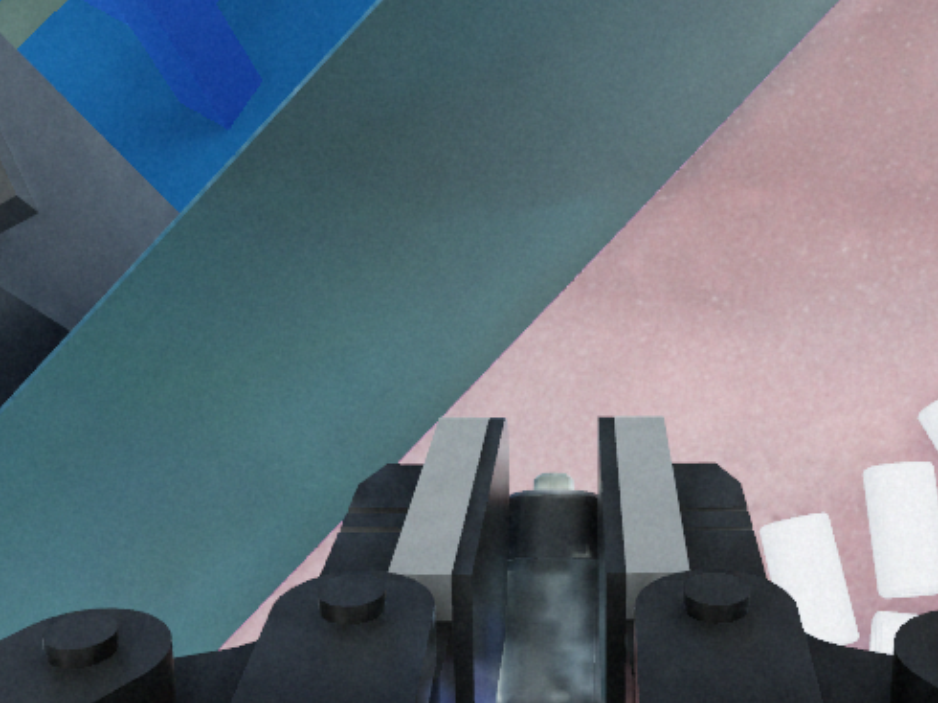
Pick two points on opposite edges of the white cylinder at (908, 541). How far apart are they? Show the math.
True span ≈ 2.5 cm
Endpoints: (898, 463), (915, 595)
Apparent span = √((915 - 898)² + (595 - 463)²) = 133 px
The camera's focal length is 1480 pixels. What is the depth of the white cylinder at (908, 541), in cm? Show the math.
Depth = focal length × true span / apparent span = 1480 × 2.5 / 133 = 27.8 cm
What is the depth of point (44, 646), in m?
0.10
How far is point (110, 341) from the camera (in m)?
0.32
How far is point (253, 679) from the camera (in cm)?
9.9
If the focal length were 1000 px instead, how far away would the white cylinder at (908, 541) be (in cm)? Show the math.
Depth = focal length × true span / apparent span = 1000 × 2.5 / 133 = 18.8 cm
